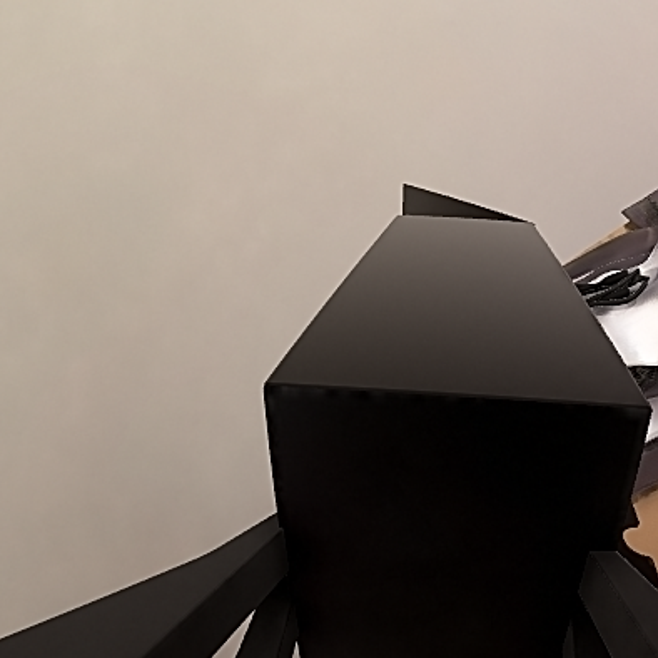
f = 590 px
Of the spot at pixel (478, 212) and the black box at pixel (443, 363), which lies nearer to the camera? Answer in a sentence.
Comparing the spot at pixel (478, 212) with the black box at pixel (443, 363), the nearer to the camera is the black box at pixel (443, 363).

Tell me the distance from the viewpoint to the spot at pixel (393, 470). Answer in a sentence.
Relative to the camera, the spot at pixel (393, 470) sits at a depth of 3.5 in.

camera to the spot at pixel (536, 463) distance pls
Answer in a sentence.
The z-distance from the camera to the spot at pixel (536, 463) is 3.3 in.

For this image, determine the depth of the spot at pixel (314, 475). Answer in a sentence.
From the viewpoint of this photo, the spot at pixel (314, 475) is 3.6 in away.

Based on this photo, what's the distance between the black box at pixel (443, 363) and the spot at pixel (393, 470)? Answer in a sentence.
The 3D distance between the black box at pixel (443, 363) and the spot at pixel (393, 470) comes to 0.8 in.

How far does the spot at pixel (368, 409) lie from the point of view of this shot? Answer in a sentence.
In this image, the depth of the spot at pixel (368, 409) is roughly 3.4 in.

Tell me the distance from the camera to the spot at pixel (421, 500). Answer in a sentence.
Along the camera's viewing axis, the spot at pixel (421, 500) is 3.5 in out.

